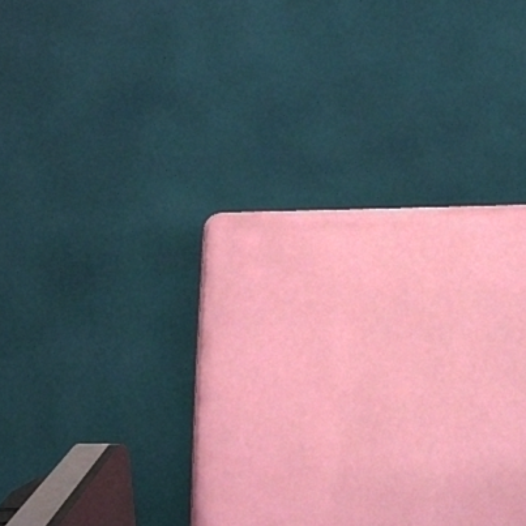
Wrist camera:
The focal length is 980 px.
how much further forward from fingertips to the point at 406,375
6 millimetres
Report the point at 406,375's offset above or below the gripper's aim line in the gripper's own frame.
16 millimetres up
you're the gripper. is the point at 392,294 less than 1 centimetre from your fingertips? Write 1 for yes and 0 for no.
0
